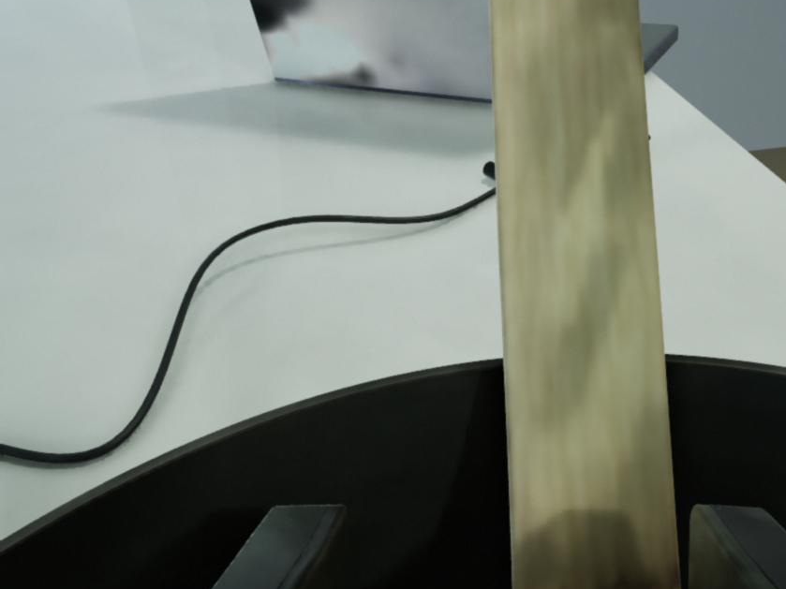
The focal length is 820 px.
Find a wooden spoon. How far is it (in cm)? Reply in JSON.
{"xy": [569, 221], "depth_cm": 11.4}
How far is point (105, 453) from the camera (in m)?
0.31
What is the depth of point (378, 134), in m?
0.59
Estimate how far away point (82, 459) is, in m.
0.30
